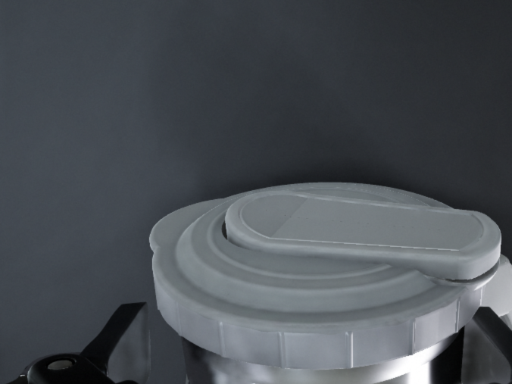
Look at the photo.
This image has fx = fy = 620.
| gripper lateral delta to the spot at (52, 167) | left 3 inches |
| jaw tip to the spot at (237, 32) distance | 3 inches |
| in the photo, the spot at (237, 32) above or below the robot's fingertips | above |
